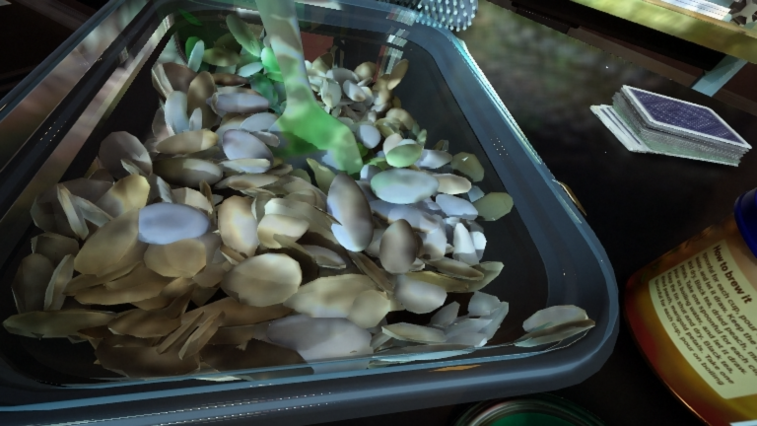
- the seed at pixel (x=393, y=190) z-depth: 10.0 centimeters
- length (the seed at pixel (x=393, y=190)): 2.4 centimeters
